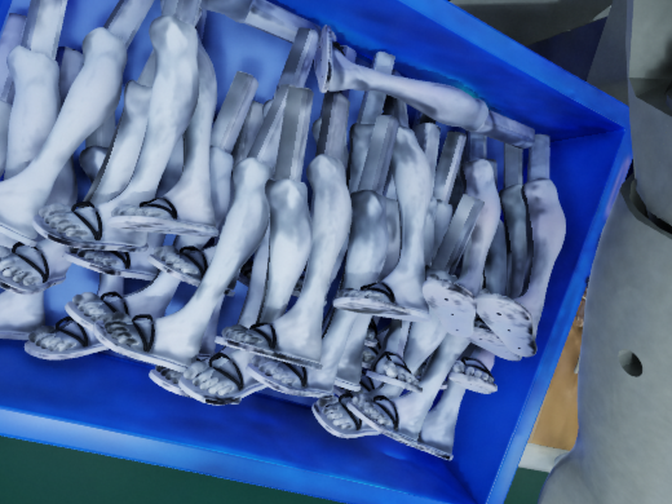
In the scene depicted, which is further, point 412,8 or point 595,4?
point 595,4

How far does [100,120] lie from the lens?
1.434 ft

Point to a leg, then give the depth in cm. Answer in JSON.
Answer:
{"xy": [288, 171], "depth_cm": 44.1}

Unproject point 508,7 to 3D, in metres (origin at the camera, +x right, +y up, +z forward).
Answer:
(0.336, 0.478, 0.967)

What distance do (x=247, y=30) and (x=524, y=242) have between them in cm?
38.8

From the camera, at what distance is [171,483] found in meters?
0.589

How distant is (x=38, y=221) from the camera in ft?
1.319

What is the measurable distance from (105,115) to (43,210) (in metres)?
0.100

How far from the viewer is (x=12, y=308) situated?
47.2 centimetres

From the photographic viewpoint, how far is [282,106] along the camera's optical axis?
464 mm

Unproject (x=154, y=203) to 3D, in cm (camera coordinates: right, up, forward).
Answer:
(-15.6, 4.2, 42.4)

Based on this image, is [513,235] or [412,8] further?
[513,235]

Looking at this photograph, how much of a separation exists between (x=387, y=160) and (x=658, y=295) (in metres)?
0.352

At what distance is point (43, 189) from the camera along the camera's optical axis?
1.364ft

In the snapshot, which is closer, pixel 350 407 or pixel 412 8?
pixel 412 8

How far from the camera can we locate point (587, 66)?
0.796m

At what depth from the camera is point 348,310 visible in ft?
1.545

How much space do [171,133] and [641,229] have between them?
35.9cm
